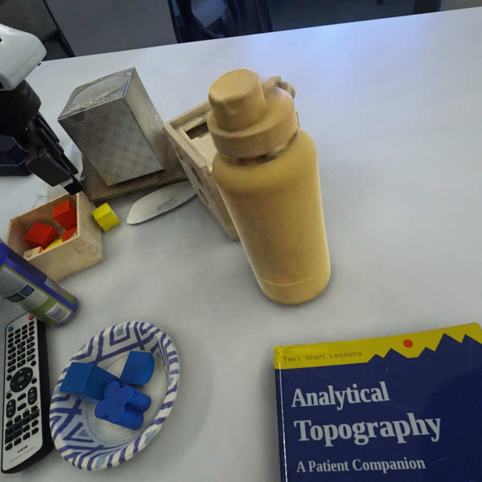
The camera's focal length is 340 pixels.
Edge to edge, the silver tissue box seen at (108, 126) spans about 15.1 cm.
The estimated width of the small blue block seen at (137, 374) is 3.4 cm.
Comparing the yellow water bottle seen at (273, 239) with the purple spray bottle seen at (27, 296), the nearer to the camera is the yellow water bottle.
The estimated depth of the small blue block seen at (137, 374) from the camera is 37.9 cm.
